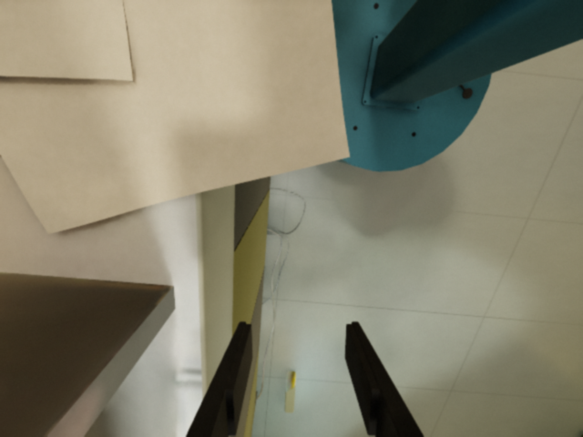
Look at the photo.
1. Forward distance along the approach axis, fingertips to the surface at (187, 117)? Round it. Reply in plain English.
In the pointing direction, the distance still to close between the jaws and the surface at (187, 117) is 2 cm.
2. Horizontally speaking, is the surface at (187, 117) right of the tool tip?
no
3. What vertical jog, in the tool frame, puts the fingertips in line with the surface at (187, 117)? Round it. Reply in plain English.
The TCP, moving up or down in the gripper frame to center on the surface at (187, 117), needs to go 13 cm up.
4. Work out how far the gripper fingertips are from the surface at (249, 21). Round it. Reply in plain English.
The Euclidean distance from the gripper fingertips to the surface at (249, 21) is 17 cm.
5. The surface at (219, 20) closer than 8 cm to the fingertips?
no
